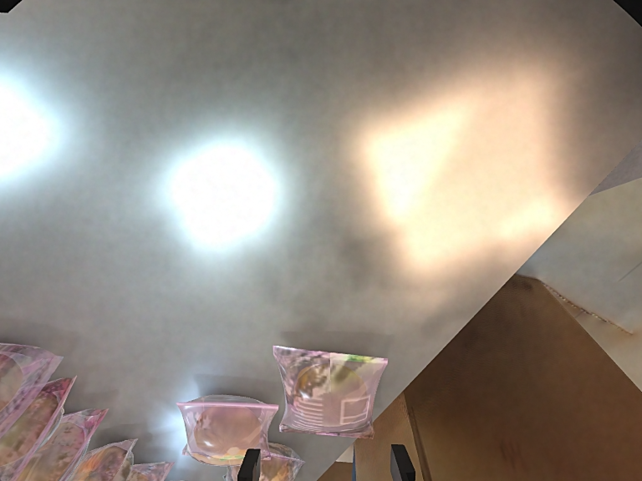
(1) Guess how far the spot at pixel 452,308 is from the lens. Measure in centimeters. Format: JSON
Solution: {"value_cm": 20.4}
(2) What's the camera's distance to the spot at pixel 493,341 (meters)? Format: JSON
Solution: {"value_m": 0.686}
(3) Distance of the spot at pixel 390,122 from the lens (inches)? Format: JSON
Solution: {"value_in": 5.7}
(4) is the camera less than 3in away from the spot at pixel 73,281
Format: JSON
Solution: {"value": false}
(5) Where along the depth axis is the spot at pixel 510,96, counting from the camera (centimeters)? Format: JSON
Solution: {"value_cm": 13.8}
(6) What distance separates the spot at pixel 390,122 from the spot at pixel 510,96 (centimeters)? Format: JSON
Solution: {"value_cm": 5.2}
